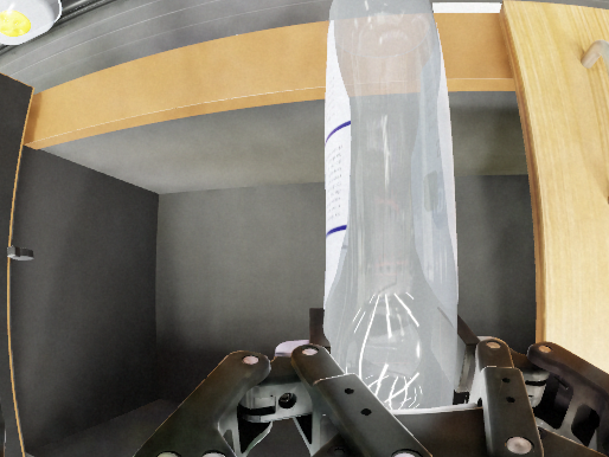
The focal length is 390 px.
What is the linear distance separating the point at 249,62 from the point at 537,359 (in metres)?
0.267

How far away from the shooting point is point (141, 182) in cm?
52.4

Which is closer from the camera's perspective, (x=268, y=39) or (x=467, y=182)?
(x=268, y=39)

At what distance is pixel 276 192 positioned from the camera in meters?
0.548

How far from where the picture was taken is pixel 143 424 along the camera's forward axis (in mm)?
438

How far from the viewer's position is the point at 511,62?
227mm

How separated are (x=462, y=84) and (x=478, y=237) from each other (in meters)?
0.280

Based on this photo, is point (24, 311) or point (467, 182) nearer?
point (24, 311)

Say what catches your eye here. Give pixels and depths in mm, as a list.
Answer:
- oval lid (25, 11): 611 mm
- clear bottle (397, 285): 112 mm

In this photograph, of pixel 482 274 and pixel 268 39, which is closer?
pixel 268 39

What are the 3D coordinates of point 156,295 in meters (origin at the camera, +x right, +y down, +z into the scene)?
(-0.229, 0.103, 0.575)

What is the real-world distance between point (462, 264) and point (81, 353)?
489mm

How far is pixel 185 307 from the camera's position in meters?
0.561

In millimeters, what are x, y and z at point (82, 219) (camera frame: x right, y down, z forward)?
(-271, -11, 429)

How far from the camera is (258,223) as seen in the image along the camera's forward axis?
54.9cm

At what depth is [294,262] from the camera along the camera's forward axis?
0.529 meters

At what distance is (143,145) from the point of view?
1.225 ft

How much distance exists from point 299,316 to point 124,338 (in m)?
0.245
